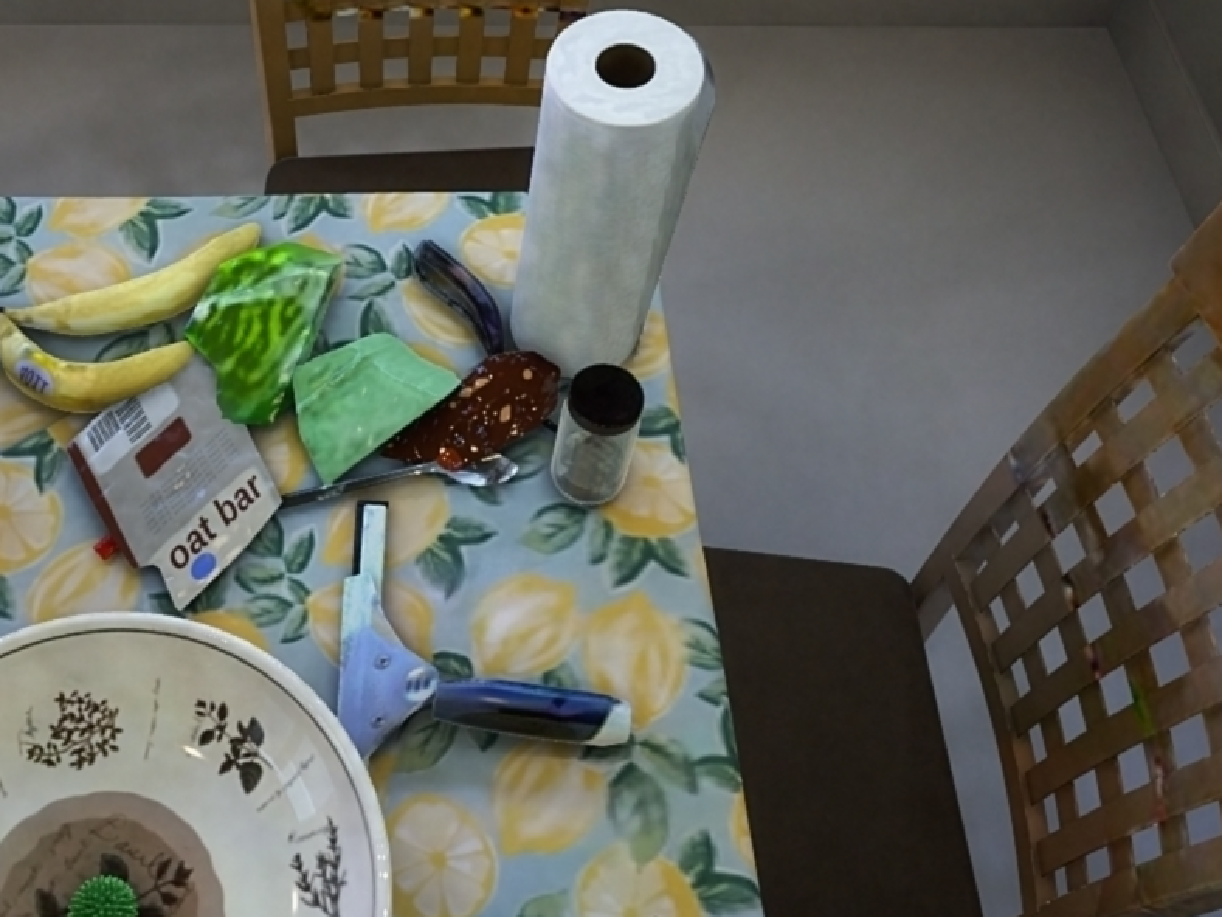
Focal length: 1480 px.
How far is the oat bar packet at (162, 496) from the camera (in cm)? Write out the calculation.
True span ≈ 11.6 cm
Opposite edges: (110, 531), (251, 437)
Apparent span = √((251 − 110)² + (531 − 437)²) = 169 px
Depth = focal length × true span / apparent span = 1480 × 11.6 / 169 = 101.6 cm
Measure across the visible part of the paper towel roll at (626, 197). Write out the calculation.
True span ≈ 10.8 cm
Opposite edges: (530, 184), (682, 205)
Apparent span = √((682 − 530)² + (205 − 184)²) = 153 px
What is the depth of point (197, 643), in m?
0.899
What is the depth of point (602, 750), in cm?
93.5
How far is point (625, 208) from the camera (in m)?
0.943
